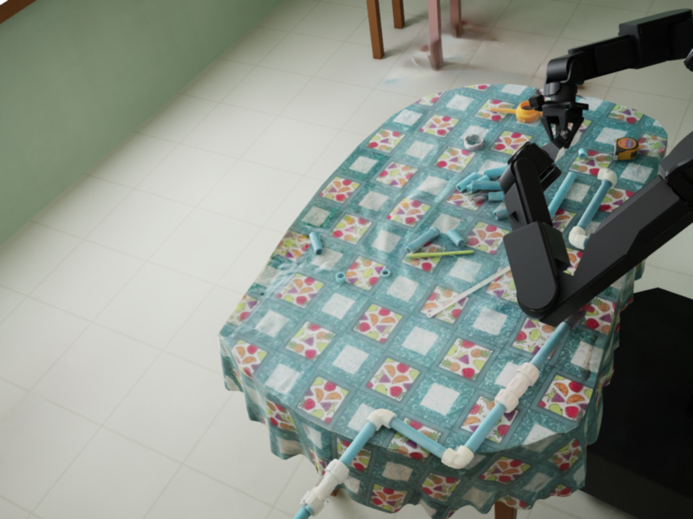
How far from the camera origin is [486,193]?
188.7 cm

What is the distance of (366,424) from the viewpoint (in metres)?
1.473

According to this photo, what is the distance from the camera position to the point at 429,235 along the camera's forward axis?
70.81 inches

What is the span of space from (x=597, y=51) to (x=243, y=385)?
1115mm

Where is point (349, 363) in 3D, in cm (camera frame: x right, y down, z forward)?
(0.6, 21.5, 160.2)

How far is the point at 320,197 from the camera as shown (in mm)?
1969

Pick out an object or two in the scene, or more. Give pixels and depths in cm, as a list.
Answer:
- white saw blade [477, 286]: 169.6 cm
- long blue pipe [561, 197]: 183.1 cm
- orange pipe threader [528, 116]: 204.9 cm
- wooden stool [437, 56]: 361.1 cm

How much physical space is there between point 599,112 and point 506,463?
1.052 meters

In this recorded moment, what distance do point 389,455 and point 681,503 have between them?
0.862 m

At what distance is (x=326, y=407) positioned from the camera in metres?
1.535

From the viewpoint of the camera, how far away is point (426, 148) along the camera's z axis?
6.723 feet

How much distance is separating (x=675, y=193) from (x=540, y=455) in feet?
1.763

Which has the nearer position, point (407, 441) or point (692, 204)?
point (692, 204)

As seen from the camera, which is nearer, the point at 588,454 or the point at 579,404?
the point at 579,404

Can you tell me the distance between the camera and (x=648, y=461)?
191.8 cm

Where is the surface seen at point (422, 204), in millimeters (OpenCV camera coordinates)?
(187, -135, 1902)

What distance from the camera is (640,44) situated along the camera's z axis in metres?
1.803

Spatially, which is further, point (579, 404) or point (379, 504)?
point (379, 504)
